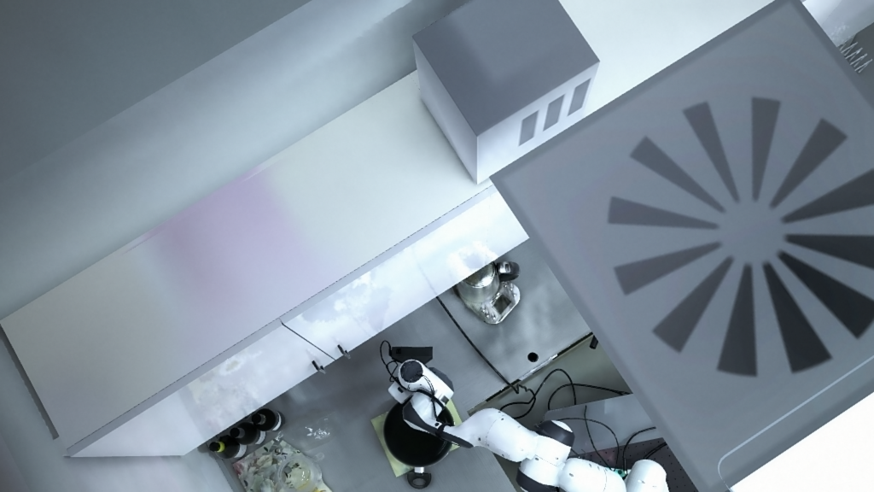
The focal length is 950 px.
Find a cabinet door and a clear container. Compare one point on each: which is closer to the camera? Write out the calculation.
Cabinet door: at (199, 405), depth ~ 226.5 cm
Clear container: at (310, 471), depth ~ 301.5 cm
Compare the depths: 226.5 < 301.5
Answer: cabinet door
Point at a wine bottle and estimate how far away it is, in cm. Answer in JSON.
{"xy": [241, 435], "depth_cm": 299.7}
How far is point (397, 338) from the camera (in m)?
3.307
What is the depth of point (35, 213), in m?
1.715
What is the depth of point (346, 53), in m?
1.860
